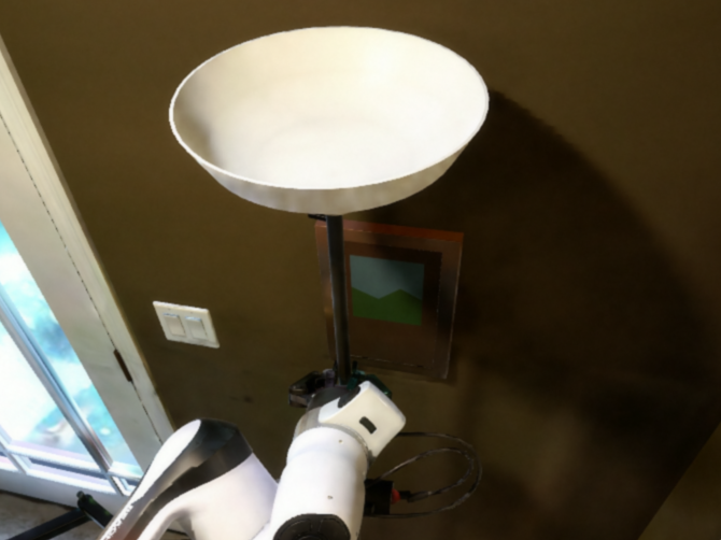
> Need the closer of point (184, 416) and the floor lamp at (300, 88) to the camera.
floor lamp at (300, 88)
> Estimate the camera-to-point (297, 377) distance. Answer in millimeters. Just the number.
1248
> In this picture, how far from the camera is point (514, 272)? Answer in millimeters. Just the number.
921
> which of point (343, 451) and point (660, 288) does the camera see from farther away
point (660, 288)
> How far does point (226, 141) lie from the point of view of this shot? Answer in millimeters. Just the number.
599
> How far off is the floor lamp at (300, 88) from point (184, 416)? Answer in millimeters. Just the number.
1045
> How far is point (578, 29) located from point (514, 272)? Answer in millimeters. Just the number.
368
